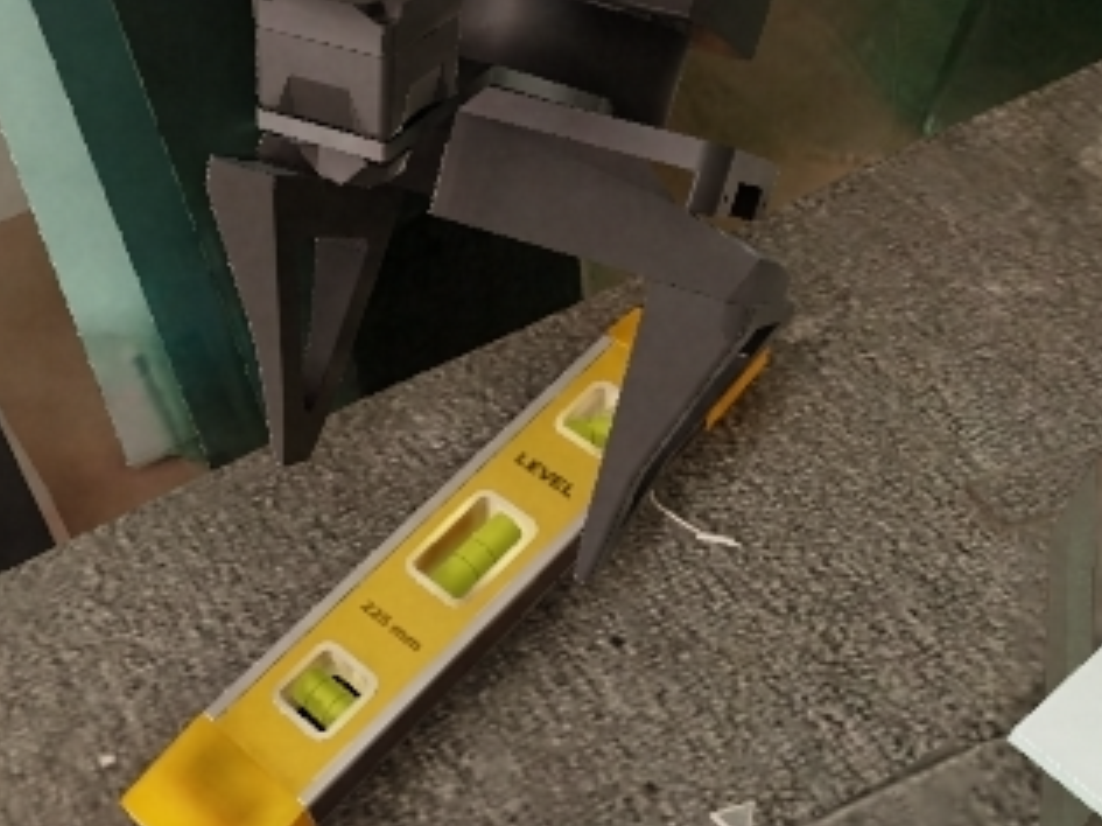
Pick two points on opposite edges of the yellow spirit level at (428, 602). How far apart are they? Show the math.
Real span ≈ 4.2 cm
Opposite edges: (376, 550), (484, 657)
Span in pixels = √((484 − 376)² + (657 − 550)²) = 152 px
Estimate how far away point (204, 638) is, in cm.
35.5
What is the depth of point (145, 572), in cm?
36.9
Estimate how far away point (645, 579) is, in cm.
35.1
